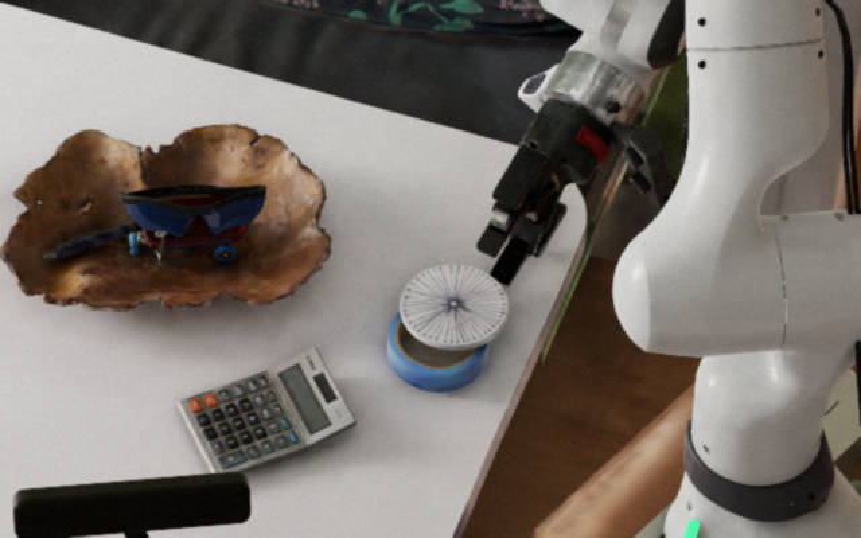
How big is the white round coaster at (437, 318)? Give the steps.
Real size ≈ 10.2 cm
Edges: (399, 308), (508, 308)
Size in the image = 508 - 399 = 109 px
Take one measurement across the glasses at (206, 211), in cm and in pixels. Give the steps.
Real size ≈ 12.3 cm
Edges: (129, 213), (259, 211)
Size in the image = √((259 - 129)² + (213 - 211)²) = 130 px
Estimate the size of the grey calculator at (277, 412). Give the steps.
Real size ≈ 14.0 cm
Edges: (197, 445), (338, 388)
Size in the image = √((338 - 197)² + (445 - 388)²) = 152 px
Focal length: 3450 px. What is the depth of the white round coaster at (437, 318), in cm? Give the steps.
Distance = focal length · real size / size in the image = 3450 · 10.2 / 109 = 322.8 cm
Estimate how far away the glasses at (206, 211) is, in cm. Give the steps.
Distance = focal length · real size / size in the image = 3450 · 12.3 / 130 = 326.4 cm
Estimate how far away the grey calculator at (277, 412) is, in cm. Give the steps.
Distance = focal length · real size / size in the image = 3450 · 14.0 / 152 = 317.8 cm
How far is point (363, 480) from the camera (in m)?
3.142
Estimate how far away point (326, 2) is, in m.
3.784
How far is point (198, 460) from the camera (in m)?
3.153
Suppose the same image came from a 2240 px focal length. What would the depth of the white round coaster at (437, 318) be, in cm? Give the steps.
Distance = focal length · real size / size in the image = 2240 · 10.2 / 109 = 209.6 cm
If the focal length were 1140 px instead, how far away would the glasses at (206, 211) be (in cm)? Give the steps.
Distance = focal length · real size / size in the image = 1140 · 12.3 / 130 = 107.9 cm
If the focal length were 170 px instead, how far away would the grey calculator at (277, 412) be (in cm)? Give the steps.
Distance = focal length · real size / size in the image = 170 · 14.0 / 152 = 15.7 cm
